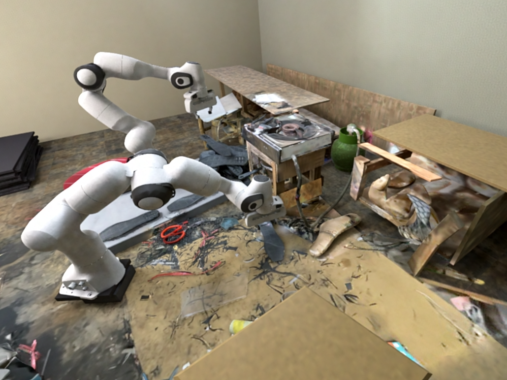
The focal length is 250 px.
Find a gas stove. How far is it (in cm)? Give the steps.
Position in the image: (301, 134)
Endpoints: (254, 146), (328, 127)
Size in pixels = sqrt((328 - 254)**2 + (146 - 127)**2) = 76 px
Real size ~ 37.4 cm
Distance from the camera = focal length * real size / size in pixels = 250 * 37.4 / 76 = 123.0 cm
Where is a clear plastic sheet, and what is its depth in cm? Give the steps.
Position in the image: (212, 292)
Endpoints: (181, 304), (246, 281)
Size in pixels = sqrt((246 - 181)**2 + (304 - 281)**2) = 69 px
Real size ~ 26.5 cm
Distance from the camera = focal length * real size / size in pixels = 250 * 26.5 / 69 = 96.0 cm
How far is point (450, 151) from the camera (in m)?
1.059
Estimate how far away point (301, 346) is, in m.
0.550
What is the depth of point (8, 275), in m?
1.126
